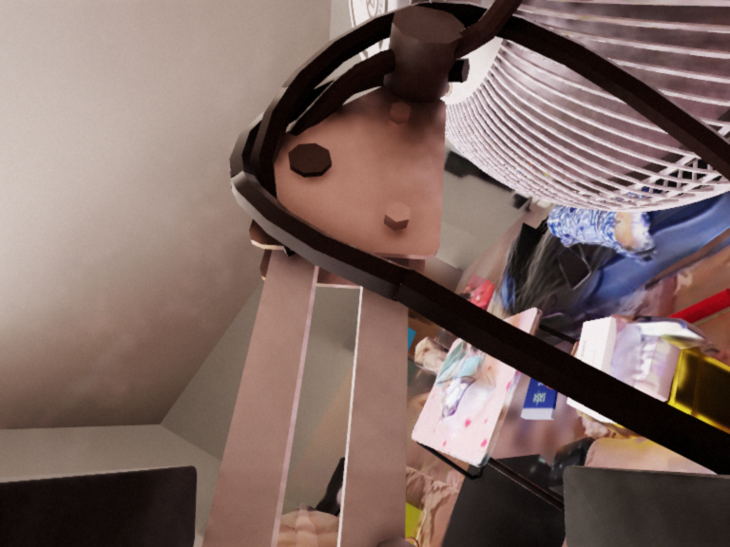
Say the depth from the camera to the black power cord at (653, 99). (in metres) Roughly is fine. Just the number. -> 0.08
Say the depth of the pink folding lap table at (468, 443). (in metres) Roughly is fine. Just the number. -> 0.82
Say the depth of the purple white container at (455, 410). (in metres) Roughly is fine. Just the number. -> 0.86
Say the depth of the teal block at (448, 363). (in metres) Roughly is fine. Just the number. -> 1.21
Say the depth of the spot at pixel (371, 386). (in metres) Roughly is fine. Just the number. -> 0.06
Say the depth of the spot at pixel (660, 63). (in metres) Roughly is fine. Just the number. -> 0.11
